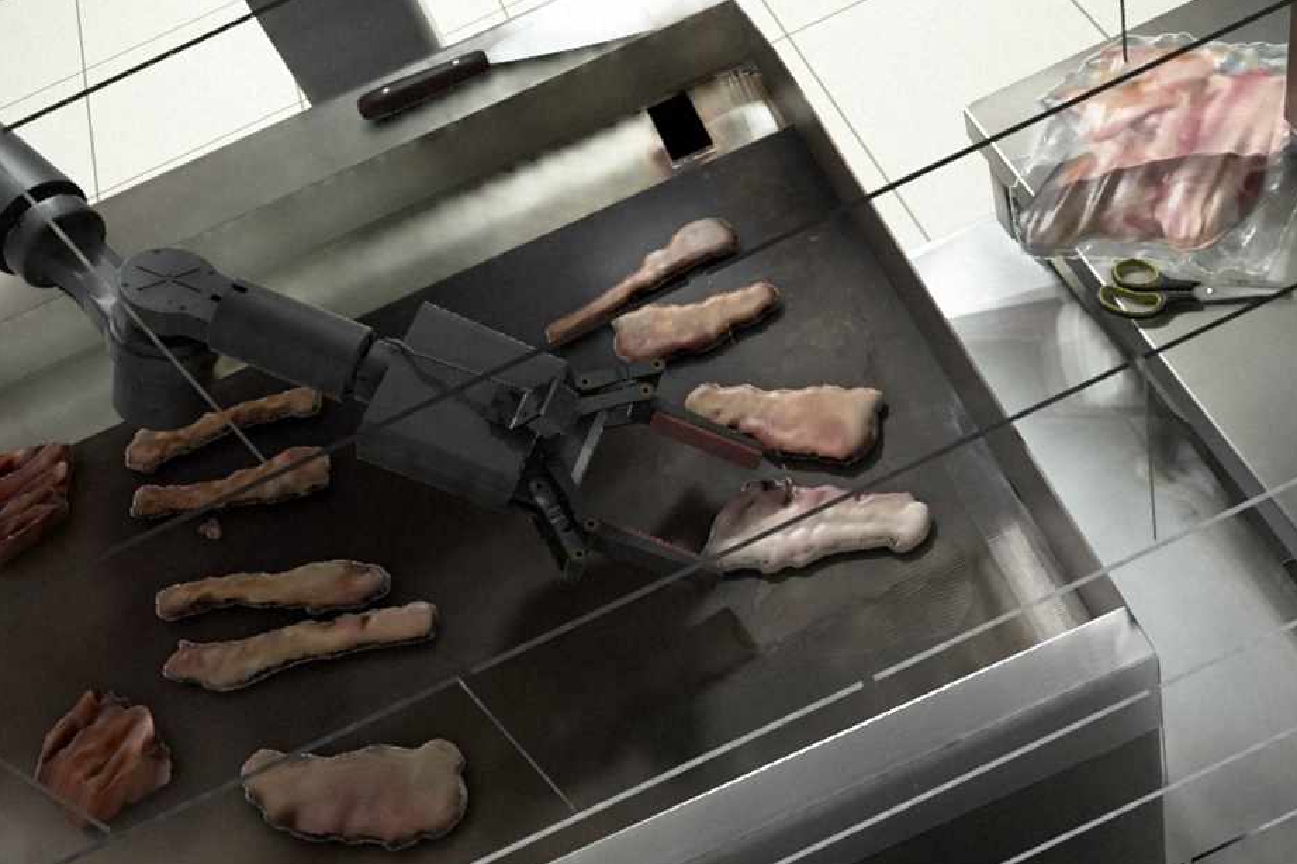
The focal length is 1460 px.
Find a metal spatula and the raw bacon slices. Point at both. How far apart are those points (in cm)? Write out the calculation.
Metal spatula: pixel (601, 4), depth ≈ 115.0 cm
Raw bacon slices: pixel (1206, 140), depth ≈ 122.4 cm
Gap in the image plane ≈ 51.0 cm
Depth gap = 122.4 − 115.0 = 7.4 cm
Total distance = √(gap in the image plane² + depth gap²) = √(51.0² + 7.4²) = 51.5 cm
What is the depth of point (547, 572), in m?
0.900
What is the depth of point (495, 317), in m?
1.045
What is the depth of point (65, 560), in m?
1.012
